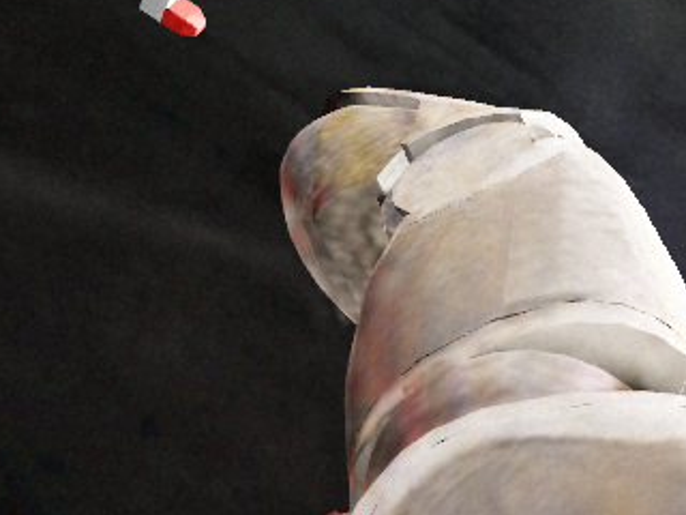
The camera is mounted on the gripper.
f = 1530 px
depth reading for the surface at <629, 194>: 10.2 centimeters
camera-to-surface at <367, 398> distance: 8.9 centimeters
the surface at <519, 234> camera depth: 9.4 centimeters
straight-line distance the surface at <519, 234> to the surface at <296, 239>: 3.3 centimeters
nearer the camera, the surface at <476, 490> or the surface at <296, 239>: the surface at <476, 490>
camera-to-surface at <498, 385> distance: 8.1 centimeters
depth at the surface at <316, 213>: 11.6 centimeters
